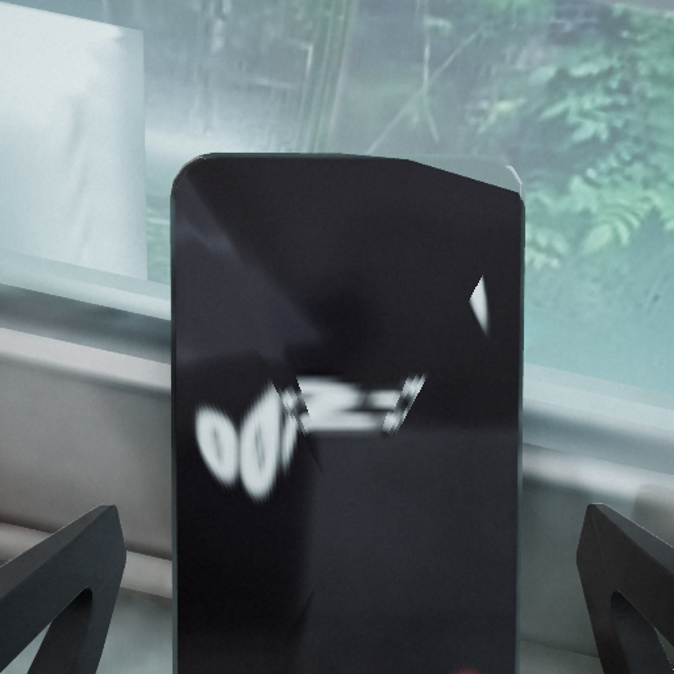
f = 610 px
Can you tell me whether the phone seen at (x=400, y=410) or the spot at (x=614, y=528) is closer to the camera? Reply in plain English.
The nearer to the camera, of the phone seen at (x=400, y=410) and the spot at (x=614, y=528), is the spot at (x=614, y=528).

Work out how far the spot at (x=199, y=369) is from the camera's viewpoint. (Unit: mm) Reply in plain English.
In this image, the depth of the spot at (x=199, y=369) is roughly 122 mm.

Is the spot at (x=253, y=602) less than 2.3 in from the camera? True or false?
False.

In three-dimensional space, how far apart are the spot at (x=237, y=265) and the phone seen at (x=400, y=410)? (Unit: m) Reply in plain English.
The real-world distance between the spot at (x=237, y=265) and the phone seen at (x=400, y=410) is approximately 0.044 m.

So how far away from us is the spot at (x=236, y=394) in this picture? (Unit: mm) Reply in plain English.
Measured from the camera, the spot at (x=236, y=394) is 122 mm away.

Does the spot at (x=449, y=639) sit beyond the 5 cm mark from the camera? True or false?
True.

